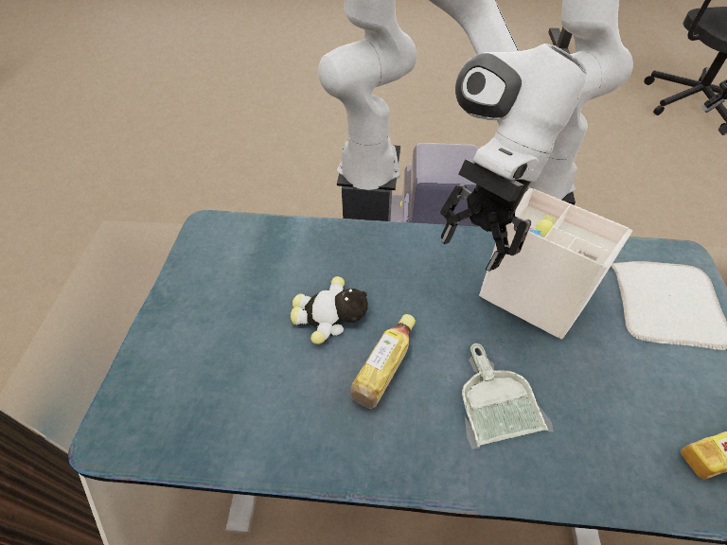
* **measured depth of the dustpan at pixel x=505, y=396:** 36.6 inches
* **the tea bottle at pixel x=379, y=366 distance to camera:** 36.5 inches
* **farther one between the yellow snack package at pixel x=705, y=462 and the surface at x=575, y=336:** The surface at x=575, y=336
* **the white cloth at pixel x=642, y=279 camera depth:** 44.5 inches
* **the surface at x=282, y=218 depth from viewpoint:** 50.2 inches
* **farther from viewpoint the surface at x=113, y=412 vs the surface at x=377, y=213:** The surface at x=377, y=213
* **farther object (the surface at x=389, y=371 | the surface at x=505, y=108):** The surface at x=389, y=371
